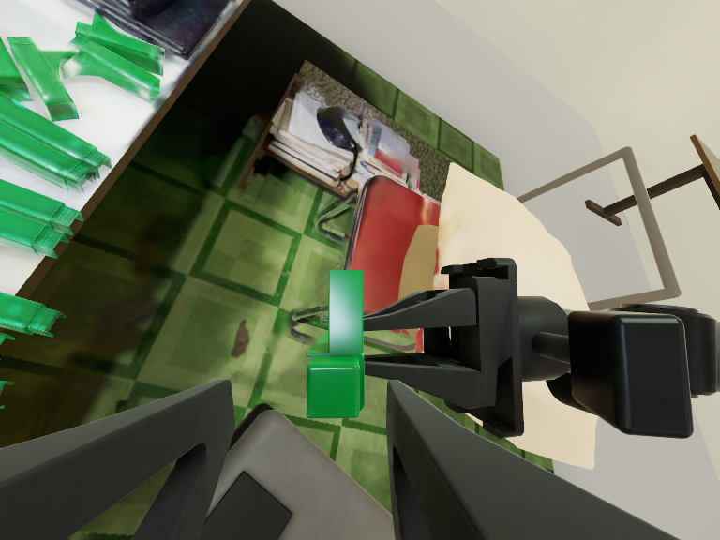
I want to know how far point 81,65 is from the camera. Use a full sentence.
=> Point 81,65 lies at roughly 0.284 m from the camera.
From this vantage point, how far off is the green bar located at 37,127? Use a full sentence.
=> In this image, the depth of the green bar located at 37,127 is roughly 0.250 m.
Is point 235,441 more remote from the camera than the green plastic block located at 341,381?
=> Yes
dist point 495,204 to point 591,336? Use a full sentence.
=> A straight line from point 495,204 to point 591,336 would be 0.483 m long.
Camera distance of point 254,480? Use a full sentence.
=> Seen from the camera, point 254,480 lies at a depth of 0.685 m.
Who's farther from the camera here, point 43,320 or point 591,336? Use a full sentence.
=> Between point 591,336 and point 43,320, the one that lies farther from the camera is point 43,320.
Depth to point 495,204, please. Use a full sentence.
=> Point 495,204 has a depth from the camera of 0.569 m.
